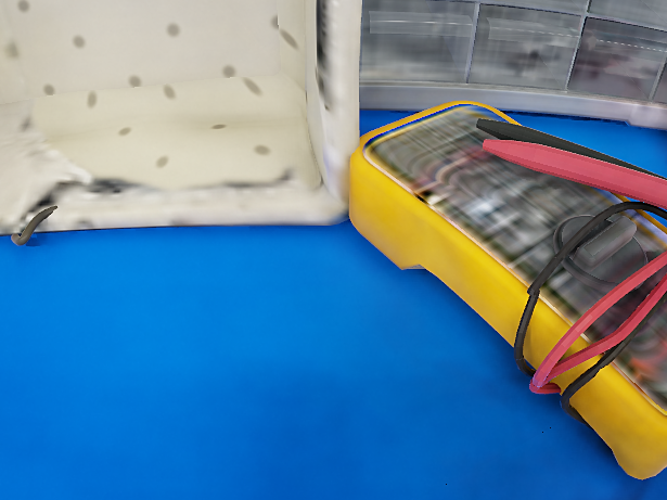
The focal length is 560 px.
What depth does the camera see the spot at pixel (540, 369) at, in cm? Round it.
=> 15
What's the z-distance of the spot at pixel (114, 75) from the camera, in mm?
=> 271
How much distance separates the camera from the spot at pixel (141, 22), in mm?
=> 251
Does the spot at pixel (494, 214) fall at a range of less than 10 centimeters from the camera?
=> No
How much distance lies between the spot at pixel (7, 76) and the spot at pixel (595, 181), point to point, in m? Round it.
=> 0.29
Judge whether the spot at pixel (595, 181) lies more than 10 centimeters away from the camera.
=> Yes
